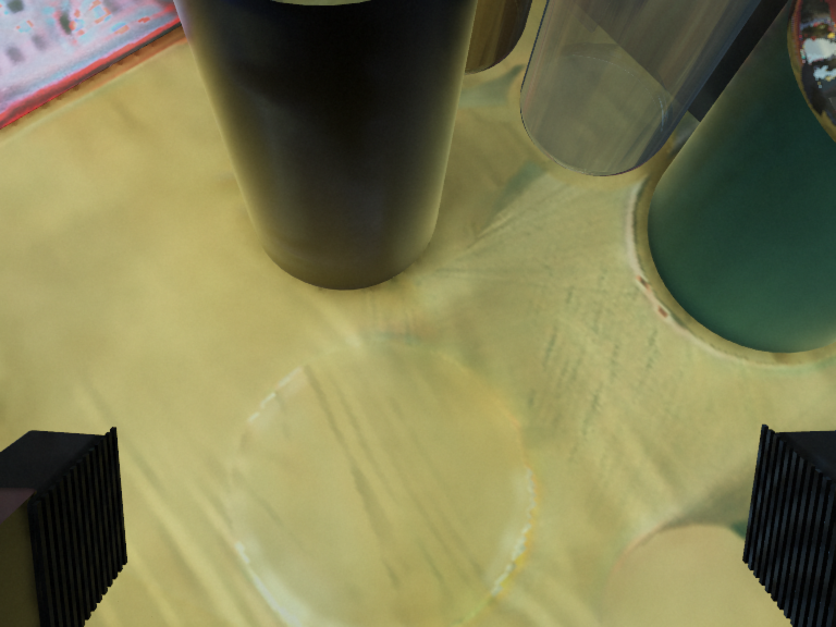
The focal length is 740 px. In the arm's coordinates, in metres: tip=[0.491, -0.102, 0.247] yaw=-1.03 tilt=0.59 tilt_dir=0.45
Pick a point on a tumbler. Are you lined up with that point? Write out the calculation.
Tumbler: pixel (306, 148)
Going straight down, the gripper lands at: (393, 546)
Error right in the image: about -0.026 m
Error up in the image: about 0.095 m
Image right, in the arm's axes = (cos(yaw), sin(yaw)) = (cos(-1.03), sin(-1.03)) = (0.515, -0.857)
Image up, in the arm's axes = (-sin(yaw), cos(yaw)) = (0.857, 0.515)
Move = error right * image right + error up * image up = -0.026 * (0.515, -0.857) + 0.095 * (0.857, 0.515) = (0.068, 0.071) m
Target = tip + move = (0.491, -0.102) + (0.068, 0.071) = (0.559, -0.031) m
Length of the move = sqrt(0.068^2 + 0.071^2) = 0.098 m
Lined up (within 0.02 m)? 0.098 >= 0.02, so no
